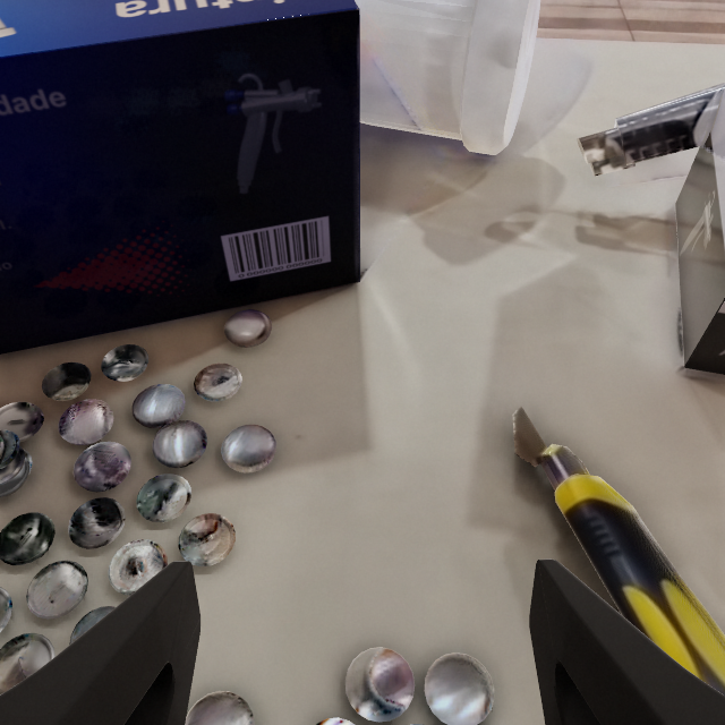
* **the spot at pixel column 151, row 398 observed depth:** 11.0 inches
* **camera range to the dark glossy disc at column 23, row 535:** 9.7 inches
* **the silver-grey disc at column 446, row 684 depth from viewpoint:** 8.3 inches
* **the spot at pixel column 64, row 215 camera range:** 10.1 inches
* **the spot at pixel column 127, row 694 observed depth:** 3.1 inches
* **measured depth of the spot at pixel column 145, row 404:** 10.9 inches
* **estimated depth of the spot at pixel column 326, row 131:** 10.3 inches
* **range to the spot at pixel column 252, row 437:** 10.5 inches
